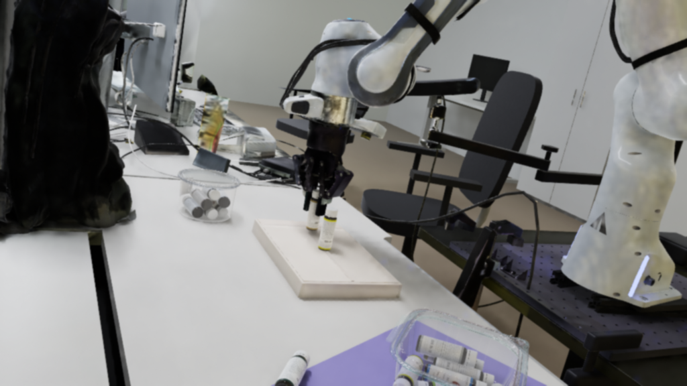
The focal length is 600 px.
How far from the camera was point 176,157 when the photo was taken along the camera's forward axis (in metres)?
1.619

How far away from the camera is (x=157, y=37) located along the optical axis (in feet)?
5.903

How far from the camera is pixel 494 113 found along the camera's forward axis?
2555 mm

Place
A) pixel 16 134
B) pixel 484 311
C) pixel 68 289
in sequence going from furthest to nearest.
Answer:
pixel 484 311 → pixel 16 134 → pixel 68 289

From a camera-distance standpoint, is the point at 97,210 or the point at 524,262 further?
the point at 524,262

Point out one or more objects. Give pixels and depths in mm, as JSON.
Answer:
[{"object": "wooden tray", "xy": [321, 271], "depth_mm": 977}, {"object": "white vial", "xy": [311, 225], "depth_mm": 1139}, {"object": "clear round tub", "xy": [202, 197], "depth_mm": 1157}]

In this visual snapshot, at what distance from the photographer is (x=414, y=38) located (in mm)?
927

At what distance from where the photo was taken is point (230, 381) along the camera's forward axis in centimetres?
68.4

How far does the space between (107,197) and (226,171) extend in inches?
19.99

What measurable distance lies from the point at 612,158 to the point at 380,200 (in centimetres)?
156.2

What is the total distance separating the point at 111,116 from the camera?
6.298ft

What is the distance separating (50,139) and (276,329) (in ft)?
1.554

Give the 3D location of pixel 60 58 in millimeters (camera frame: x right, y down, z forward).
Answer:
(-437, -208, 928)

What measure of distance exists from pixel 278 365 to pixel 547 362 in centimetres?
202.9

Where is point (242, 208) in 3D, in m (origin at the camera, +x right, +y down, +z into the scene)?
(-0.220, 0.033, 1.306)

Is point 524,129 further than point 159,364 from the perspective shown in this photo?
Yes

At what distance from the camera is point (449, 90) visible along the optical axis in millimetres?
1242

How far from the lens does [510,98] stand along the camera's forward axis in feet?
7.993
